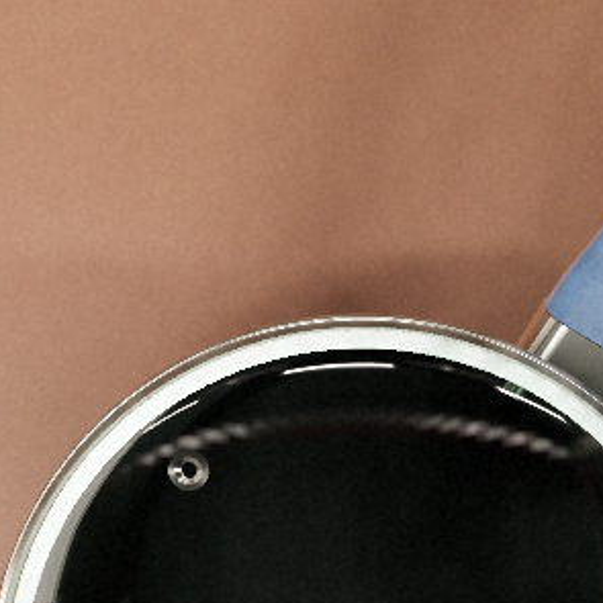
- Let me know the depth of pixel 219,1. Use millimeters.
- The camera is 323 mm from pixel 219,1.
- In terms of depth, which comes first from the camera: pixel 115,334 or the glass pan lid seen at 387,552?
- the glass pan lid seen at 387,552
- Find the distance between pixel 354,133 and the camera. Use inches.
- The depth is 12.5 in.
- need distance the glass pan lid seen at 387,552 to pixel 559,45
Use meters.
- It's about 0.181 m.
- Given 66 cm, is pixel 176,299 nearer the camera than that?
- Yes.
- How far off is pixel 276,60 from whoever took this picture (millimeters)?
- It's 320 mm away.
